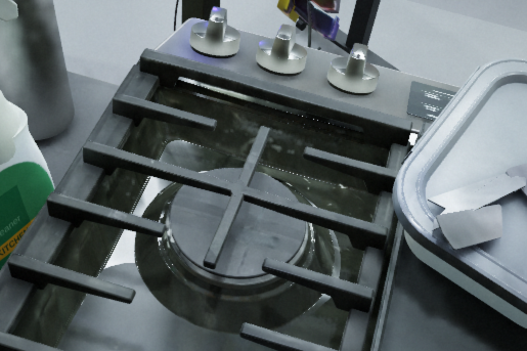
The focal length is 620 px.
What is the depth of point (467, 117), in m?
0.456
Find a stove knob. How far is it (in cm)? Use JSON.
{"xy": [343, 71], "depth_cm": 59.5}
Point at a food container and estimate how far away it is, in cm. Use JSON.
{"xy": [472, 214], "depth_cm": 40.9}
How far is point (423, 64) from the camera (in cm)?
209.9
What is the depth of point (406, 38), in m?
2.170
